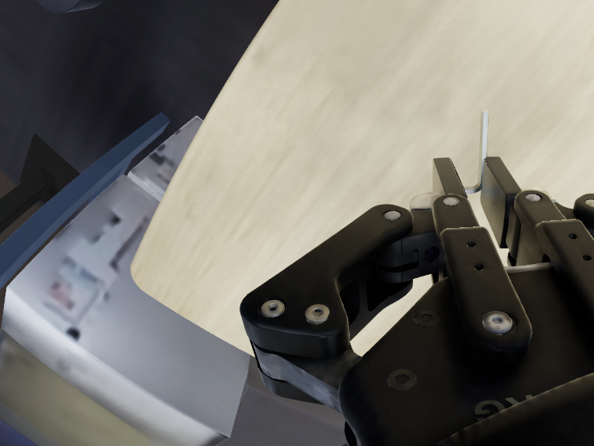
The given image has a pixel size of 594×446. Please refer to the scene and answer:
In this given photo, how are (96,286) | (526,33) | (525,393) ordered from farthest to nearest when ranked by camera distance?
1. (96,286)
2. (526,33)
3. (525,393)

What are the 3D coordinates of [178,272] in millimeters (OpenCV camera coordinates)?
(-77, 33, 263)

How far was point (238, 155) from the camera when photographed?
0.698 ft

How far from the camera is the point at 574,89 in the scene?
0.163m

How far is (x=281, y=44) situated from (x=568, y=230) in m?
0.147

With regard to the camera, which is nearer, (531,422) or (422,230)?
(531,422)

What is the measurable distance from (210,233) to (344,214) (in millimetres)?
80

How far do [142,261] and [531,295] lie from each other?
0.787 ft

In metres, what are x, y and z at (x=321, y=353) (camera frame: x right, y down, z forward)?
(0.004, 0.027, 0.083)

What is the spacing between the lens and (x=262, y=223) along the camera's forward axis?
0.232 meters

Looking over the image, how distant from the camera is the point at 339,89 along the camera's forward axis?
0.186 meters

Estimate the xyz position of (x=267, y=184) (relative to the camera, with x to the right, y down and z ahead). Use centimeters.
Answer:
(-1.6, -2.0, 21.9)

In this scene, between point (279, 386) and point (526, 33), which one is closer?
point (279, 386)

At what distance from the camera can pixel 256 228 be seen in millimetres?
234

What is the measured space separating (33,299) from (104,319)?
0.096 meters

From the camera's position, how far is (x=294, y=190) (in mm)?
218

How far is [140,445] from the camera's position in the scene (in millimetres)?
517

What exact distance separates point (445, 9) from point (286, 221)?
136 millimetres

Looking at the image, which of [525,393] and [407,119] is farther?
[407,119]

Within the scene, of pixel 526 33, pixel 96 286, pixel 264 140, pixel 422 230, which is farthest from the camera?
pixel 96 286

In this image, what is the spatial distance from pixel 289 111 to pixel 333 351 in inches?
5.46

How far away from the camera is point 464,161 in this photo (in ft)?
0.635

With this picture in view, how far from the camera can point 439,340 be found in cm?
7.5
